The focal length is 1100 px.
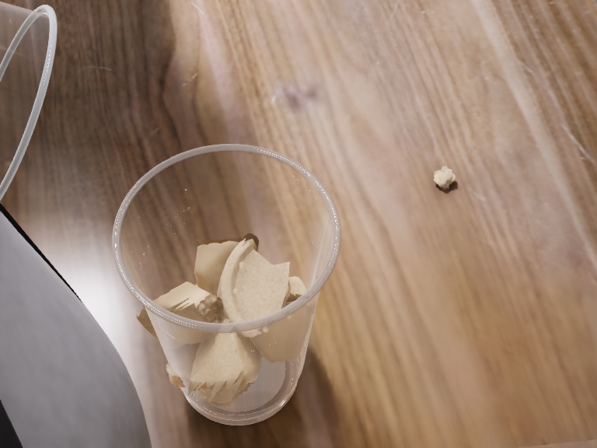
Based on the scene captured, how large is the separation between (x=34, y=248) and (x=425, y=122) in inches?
17.59

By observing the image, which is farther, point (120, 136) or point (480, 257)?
point (120, 136)

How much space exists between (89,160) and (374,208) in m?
0.167

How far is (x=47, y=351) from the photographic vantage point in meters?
0.203

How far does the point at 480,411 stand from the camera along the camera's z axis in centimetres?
54.4

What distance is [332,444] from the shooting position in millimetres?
533

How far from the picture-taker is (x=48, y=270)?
0.738 feet

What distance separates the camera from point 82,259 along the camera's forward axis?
595mm

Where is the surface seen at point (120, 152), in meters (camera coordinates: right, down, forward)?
(-0.104, -0.041, 0.639)

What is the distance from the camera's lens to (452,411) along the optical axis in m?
0.544

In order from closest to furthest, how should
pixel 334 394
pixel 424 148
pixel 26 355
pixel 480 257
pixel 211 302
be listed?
pixel 26 355
pixel 211 302
pixel 334 394
pixel 480 257
pixel 424 148

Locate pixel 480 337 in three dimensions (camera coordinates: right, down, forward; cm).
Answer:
(9.4, 5.9, 56.8)

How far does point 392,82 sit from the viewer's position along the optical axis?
0.671 meters

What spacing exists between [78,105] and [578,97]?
0.990 feet

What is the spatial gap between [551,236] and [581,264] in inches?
0.88

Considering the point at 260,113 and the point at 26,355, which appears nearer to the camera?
the point at 26,355

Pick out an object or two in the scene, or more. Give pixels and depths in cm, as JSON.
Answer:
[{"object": "clear cup", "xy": [253, 184], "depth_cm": 49.6}]

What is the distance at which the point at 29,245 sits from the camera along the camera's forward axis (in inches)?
8.91
